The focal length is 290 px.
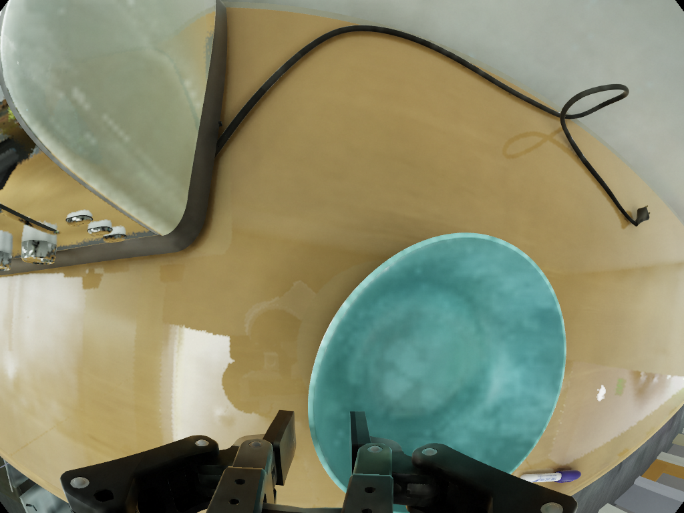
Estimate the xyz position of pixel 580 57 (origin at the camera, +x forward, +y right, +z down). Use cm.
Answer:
(20.6, 29.1, -24.3)

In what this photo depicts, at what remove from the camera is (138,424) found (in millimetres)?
155

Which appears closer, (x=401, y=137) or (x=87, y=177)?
(x=87, y=177)

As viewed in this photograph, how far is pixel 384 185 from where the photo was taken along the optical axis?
21.2 cm

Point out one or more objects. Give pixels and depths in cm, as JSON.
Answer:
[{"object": "black power cord", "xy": [245, 110], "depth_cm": 19.1}]

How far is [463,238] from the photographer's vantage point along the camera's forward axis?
14.1 centimetres

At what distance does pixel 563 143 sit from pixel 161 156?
40.4cm

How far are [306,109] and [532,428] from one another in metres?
0.29

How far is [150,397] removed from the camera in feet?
0.53

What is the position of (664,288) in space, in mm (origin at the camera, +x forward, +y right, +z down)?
(314, 642, 63)

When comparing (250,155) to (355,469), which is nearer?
(355,469)

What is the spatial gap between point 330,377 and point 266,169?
0.484 feet

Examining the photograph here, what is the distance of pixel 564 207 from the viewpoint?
0.25 m

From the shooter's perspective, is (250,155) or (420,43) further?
(420,43)

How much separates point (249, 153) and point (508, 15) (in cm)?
30.8

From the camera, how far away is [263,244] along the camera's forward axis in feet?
0.62

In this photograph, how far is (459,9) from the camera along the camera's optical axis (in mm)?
213

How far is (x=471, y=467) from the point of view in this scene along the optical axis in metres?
0.07
